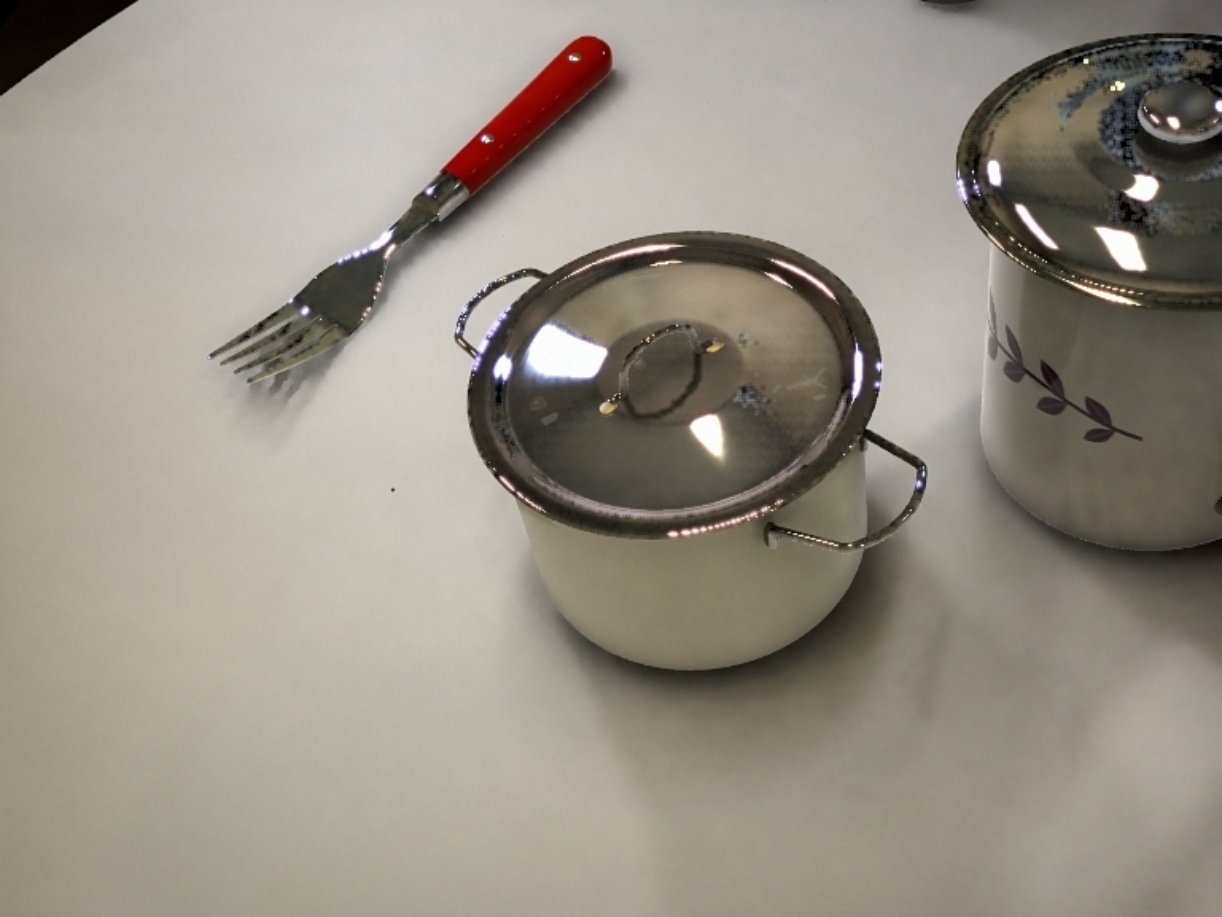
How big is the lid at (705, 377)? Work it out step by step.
Actual size ≈ 9.9 cm
Opposite edges: (471, 436), (876, 335)
Size in pixels = sqrt((876 - 471)^2 + (436 - 335)^2) = 417 px
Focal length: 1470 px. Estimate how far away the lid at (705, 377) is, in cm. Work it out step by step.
Distance = focal length * actual size / size in pixels = 1470 * 9.9 / 417 = 34.9 cm
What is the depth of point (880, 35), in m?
0.535
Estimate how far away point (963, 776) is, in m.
0.347
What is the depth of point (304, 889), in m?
0.354
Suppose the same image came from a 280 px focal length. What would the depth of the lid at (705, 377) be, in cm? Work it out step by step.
Distance = focal length * actual size / size in pixels = 280 * 9.9 / 417 = 6.6 cm
